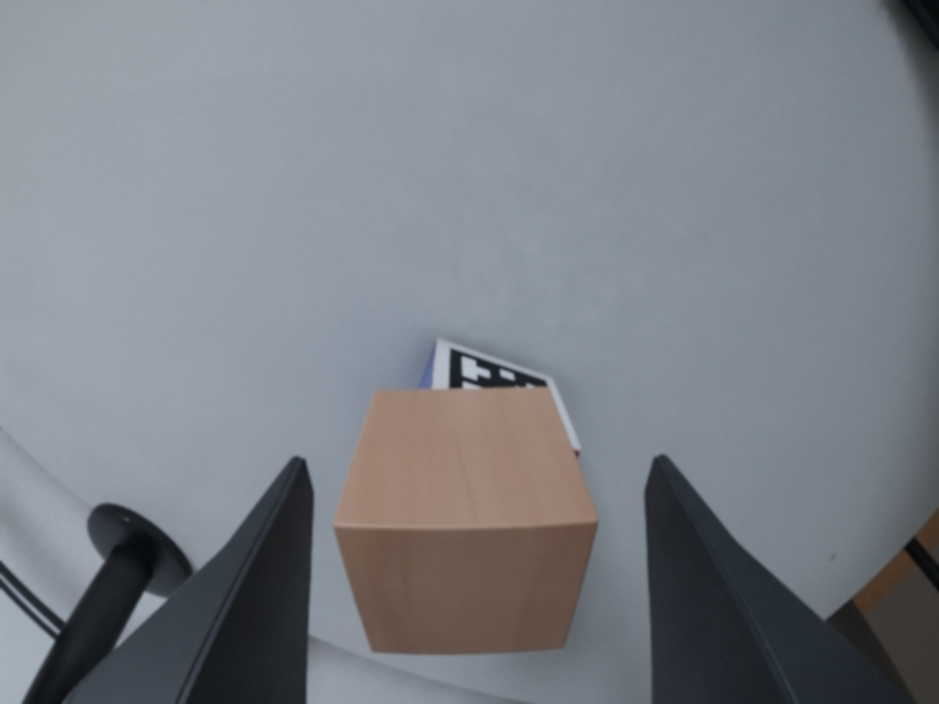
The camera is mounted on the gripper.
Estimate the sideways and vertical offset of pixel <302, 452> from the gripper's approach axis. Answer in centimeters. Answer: 6.5cm to the left / 3.7cm down
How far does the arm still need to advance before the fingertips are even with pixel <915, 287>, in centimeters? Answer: 6.3cm
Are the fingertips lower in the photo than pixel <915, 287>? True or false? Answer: true
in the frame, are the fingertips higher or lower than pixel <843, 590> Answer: higher
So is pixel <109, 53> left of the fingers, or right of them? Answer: left
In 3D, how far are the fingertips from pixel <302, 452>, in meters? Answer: 0.092m
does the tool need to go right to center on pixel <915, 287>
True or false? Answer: true
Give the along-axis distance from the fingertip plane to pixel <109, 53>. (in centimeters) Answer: 5.7cm
